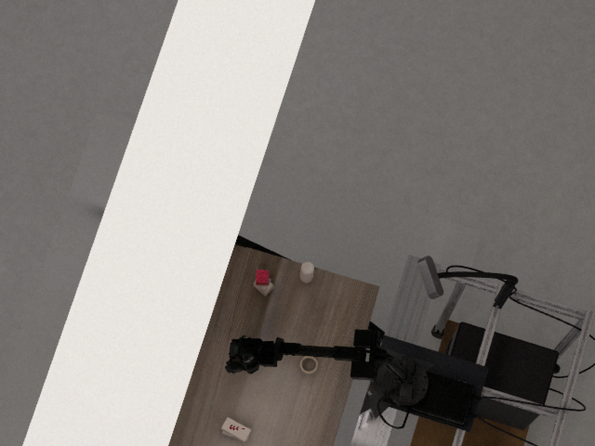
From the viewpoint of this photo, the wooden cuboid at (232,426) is 13.7 ft away.
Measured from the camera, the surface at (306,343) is 14.0 ft away.
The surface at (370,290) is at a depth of 14.1 ft.
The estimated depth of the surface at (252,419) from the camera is 13.9 ft.
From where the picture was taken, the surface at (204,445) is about 13.8 ft away.
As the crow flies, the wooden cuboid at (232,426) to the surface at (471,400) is 1.8 ft.
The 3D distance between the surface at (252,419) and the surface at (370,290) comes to 1.3 ft.
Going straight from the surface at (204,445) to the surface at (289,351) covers 1.3 ft.
